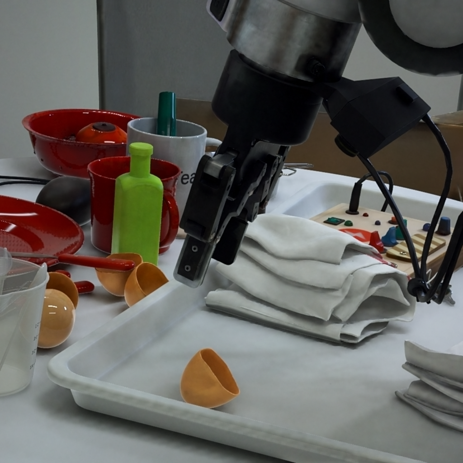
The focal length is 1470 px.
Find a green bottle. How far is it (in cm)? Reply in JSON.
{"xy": [141, 202], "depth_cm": 136.3}
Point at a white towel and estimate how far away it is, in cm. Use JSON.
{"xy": [333, 281], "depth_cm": 123.9}
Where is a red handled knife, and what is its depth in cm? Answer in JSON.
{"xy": [106, 264], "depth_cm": 129.5}
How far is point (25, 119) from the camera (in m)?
1.692
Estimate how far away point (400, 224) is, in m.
1.148
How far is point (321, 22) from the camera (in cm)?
99.6
